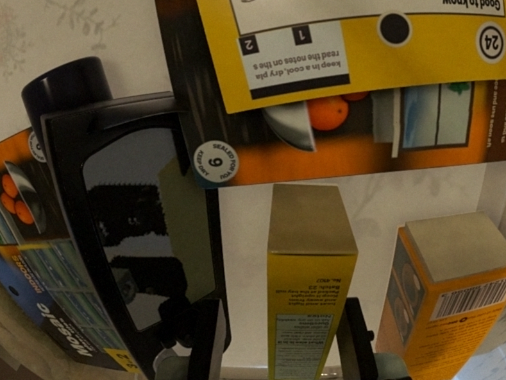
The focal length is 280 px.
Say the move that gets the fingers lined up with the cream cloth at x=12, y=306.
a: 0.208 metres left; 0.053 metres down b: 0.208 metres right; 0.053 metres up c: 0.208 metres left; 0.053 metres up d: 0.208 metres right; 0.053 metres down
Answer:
a
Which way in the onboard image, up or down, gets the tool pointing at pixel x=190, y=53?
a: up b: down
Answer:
a
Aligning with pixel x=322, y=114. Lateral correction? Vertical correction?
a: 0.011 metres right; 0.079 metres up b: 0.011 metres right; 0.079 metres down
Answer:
a
